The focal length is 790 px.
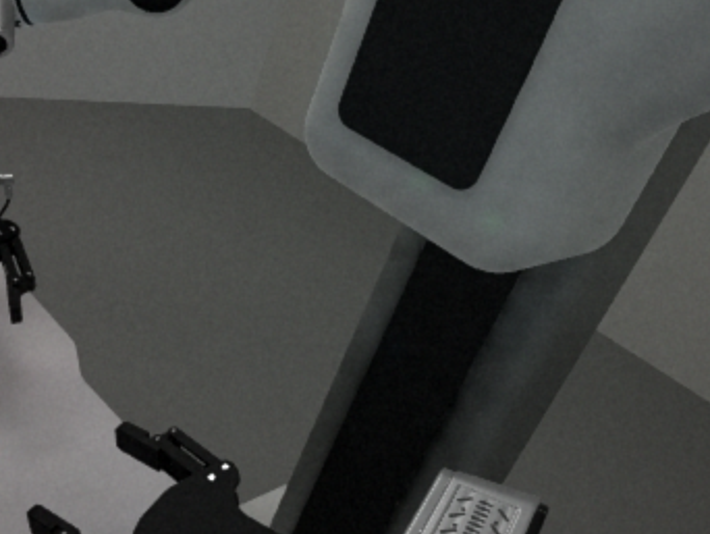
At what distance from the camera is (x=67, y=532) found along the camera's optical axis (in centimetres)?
36.8

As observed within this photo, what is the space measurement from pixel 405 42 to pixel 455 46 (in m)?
0.037

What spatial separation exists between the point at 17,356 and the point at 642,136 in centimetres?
47.9

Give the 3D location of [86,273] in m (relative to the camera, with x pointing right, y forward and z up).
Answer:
(-0.772, 2.184, -0.018)

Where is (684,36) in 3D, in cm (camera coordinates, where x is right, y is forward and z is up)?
(17.0, 44.6, 12.1)

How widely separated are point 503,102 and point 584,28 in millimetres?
58

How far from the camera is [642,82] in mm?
464

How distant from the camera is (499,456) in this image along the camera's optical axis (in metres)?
0.814

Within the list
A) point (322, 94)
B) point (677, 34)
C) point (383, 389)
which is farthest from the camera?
point (383, 389)

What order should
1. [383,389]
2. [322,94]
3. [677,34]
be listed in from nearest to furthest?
[677,34] < [322,94] < [383,389]

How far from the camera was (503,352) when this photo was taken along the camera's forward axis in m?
0.712

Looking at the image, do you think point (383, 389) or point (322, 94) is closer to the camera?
point (322, 94)

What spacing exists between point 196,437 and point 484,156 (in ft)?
4.644

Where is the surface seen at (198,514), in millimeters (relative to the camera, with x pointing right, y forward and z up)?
(-78, 385, -123)

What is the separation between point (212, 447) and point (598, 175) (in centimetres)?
140.4

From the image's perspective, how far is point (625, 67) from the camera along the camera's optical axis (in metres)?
0.459

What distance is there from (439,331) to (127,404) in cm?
121.2

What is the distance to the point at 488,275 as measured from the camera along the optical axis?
0.708 metres

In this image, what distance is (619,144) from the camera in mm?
506

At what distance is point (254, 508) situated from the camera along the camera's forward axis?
3.950ft

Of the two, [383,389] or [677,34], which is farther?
[383,389]

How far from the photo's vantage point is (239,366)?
2.078 meters
